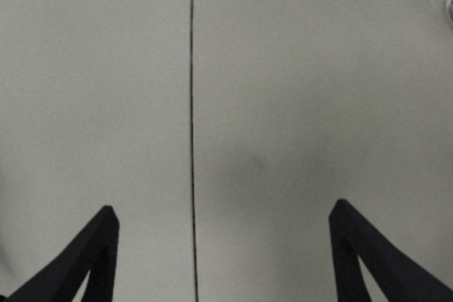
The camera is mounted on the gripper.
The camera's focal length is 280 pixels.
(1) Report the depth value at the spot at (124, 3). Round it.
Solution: Around 38 centimetres.
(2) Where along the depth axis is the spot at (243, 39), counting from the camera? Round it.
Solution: Around 34 centimetres.
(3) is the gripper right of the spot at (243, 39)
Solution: No.
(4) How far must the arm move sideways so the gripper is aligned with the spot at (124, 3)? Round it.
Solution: Left: 14 centimetres.
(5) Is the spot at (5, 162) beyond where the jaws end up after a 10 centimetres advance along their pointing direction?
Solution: Yes.
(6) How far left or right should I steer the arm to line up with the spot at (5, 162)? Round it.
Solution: Left: 33 centimetres.
